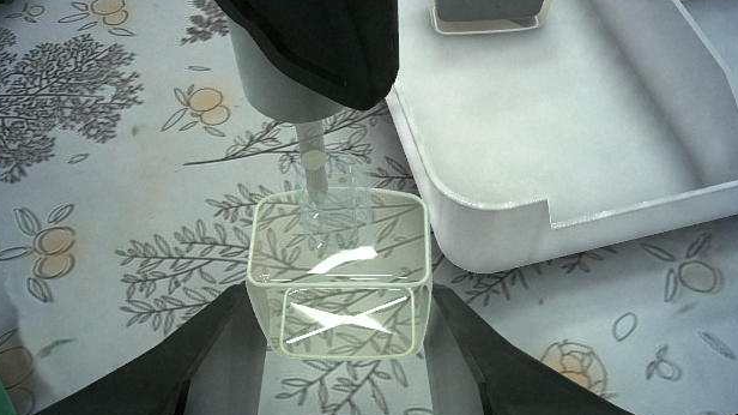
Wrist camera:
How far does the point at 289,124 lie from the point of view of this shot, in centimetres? 23.3 cm
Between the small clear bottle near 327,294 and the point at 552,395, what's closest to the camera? the point at 552,395
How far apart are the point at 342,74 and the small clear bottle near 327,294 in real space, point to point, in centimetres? 5.8 cm
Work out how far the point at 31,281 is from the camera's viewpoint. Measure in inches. 8.0 in
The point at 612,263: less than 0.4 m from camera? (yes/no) yes
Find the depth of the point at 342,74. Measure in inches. 2.9 in
